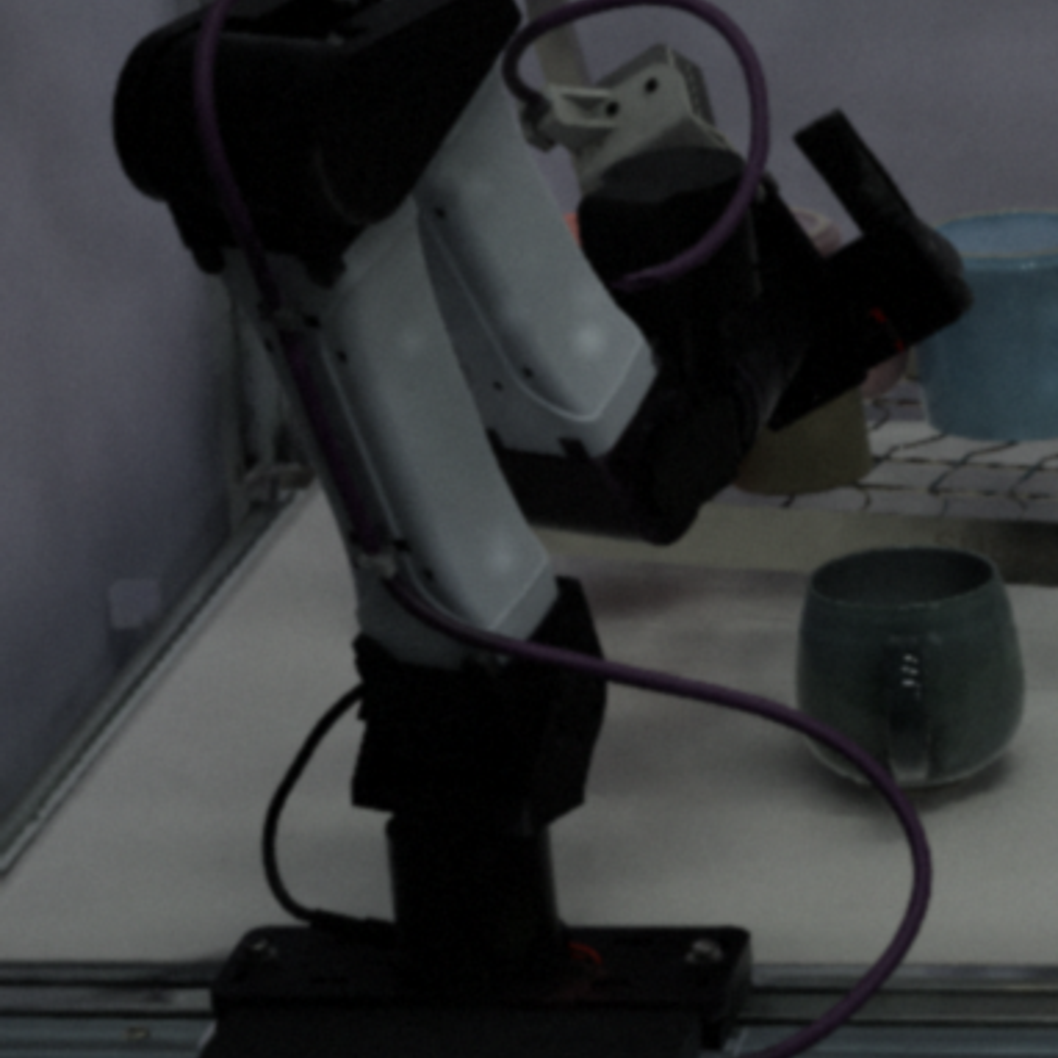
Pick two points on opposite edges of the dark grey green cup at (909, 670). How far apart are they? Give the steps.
True size ≈ 9.7 cm
Edges: (792, 670), (1024, 670)
Apparent size = 1024 − 792 = 232 px
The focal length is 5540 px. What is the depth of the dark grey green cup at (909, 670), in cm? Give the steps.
Distance from the camera = focal length × true size / apparent size = 5540 × 9.7 / 232 = 231.6 cm
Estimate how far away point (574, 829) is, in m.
2.305
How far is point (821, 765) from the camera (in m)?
2.359
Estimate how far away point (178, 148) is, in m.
1.936
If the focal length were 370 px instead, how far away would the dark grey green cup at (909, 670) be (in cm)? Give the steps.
Distance from the camera = focal length × true size / apparent size = 370 × 9.7 / 232 = 15.5 cm
